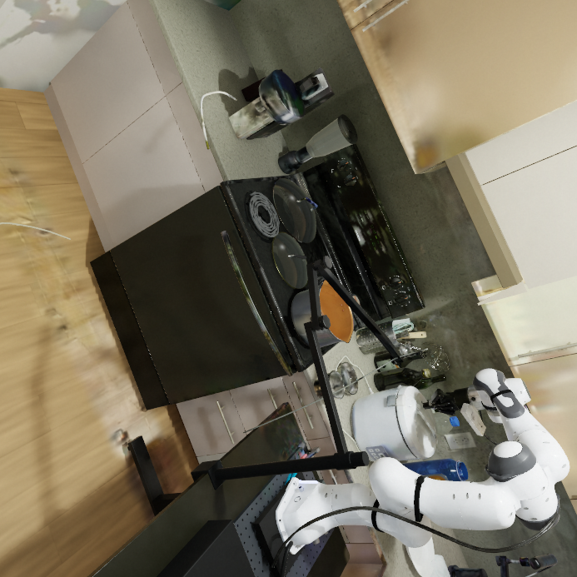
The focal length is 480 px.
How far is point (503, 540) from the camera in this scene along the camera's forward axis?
2366mm

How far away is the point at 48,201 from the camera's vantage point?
7.238 feet

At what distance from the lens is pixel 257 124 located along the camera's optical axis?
6.424ft

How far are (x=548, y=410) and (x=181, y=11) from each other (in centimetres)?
214.1

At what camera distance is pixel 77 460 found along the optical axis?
6.519 ft

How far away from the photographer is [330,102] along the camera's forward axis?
2.229 meters

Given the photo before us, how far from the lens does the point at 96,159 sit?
225.0cm

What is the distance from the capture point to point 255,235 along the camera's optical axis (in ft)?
6.029

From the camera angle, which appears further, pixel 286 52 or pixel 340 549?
pixel 286 52

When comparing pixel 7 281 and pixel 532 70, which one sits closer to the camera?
pixel 532 70

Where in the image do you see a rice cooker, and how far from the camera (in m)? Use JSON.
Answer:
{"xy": [407, 423], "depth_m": 1.890}

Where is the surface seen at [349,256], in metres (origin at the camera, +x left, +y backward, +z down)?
(-0.274, -2.276, -0.153)

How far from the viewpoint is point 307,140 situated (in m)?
2.325

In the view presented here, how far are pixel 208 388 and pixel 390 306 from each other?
86.4 cm

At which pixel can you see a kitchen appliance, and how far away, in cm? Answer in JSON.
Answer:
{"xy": [276, 101], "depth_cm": 180.9}

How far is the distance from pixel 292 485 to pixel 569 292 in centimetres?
112.8

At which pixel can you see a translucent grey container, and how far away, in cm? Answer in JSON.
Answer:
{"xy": [315, 149], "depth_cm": 213.2}

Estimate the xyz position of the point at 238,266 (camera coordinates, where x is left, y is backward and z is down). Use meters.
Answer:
(0.187, -1.775, -0.086)

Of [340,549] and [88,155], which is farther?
[88,155]

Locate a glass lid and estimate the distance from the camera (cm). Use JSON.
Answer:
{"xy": [288, 258], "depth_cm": 191.9}

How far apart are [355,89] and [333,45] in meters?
0.230
